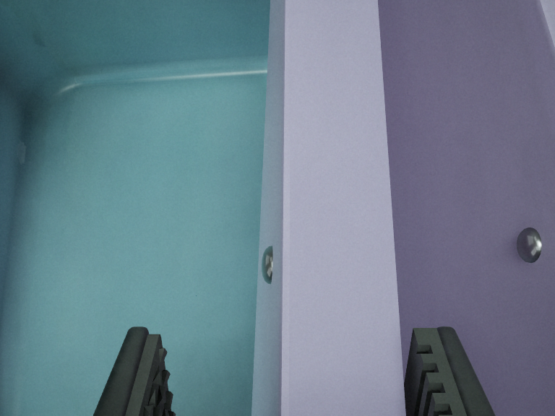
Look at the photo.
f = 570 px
(1) Is the spot at x=71, y=161 less than 7in out from the lens? Answer in JSON.
Solution: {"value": false}
(2) Is the spot at x=286, y=313 less than 6in out from the lens? Answer in JSON.
Solution: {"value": true}
(3) Is the spot at x=232, y=413 less than 6in out from the lens? Answer in JSON.
Solution: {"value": false}
